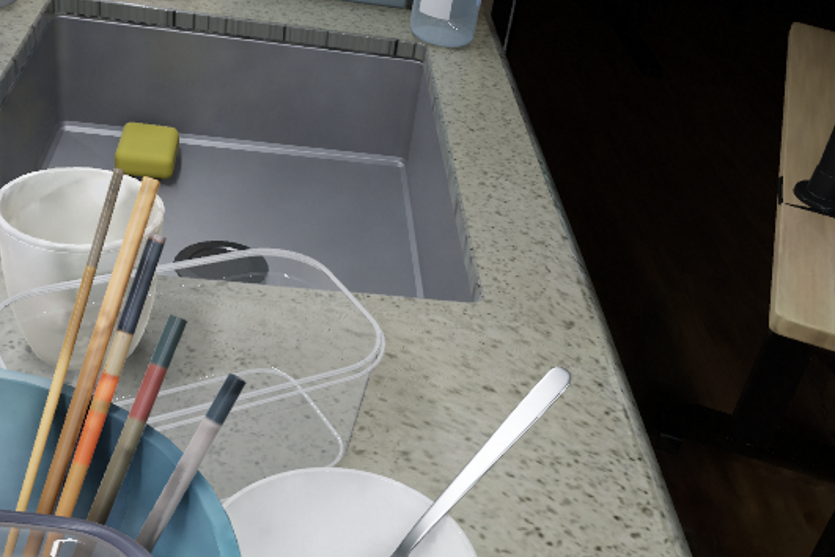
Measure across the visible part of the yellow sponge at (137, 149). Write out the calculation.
Actual span: about 6.0 cm
Opposite edges: (117, 147), (176, 154)
Span in the image = sqrt((176 - 117)^2 + (154 - 147)^2) = 59 px
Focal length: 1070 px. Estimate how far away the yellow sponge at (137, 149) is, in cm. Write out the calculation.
Distance from the camera = focal length * actual span / span in the image = 1070 * 6.0 / 59 = 108.8 cm
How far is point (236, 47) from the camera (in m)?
1.171
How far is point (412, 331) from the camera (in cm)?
72.8
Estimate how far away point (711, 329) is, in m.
2.460
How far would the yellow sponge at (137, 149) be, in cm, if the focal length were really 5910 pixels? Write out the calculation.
Distance from the camera = focal length * actual span / span in the image = 5910 * 6.0 / 59 = 601.0 cm
